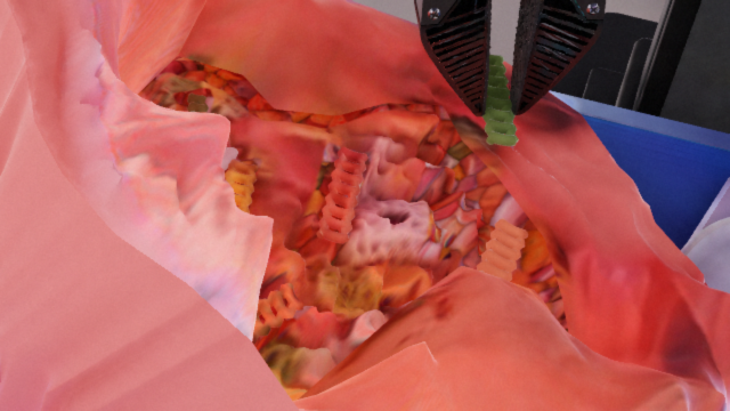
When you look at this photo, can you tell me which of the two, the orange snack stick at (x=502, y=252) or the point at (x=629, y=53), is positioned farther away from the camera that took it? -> the point at (x=629, y=53)
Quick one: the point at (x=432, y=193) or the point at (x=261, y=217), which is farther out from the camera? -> the point at (x=432, y=193)
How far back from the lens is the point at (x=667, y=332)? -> 15 inches
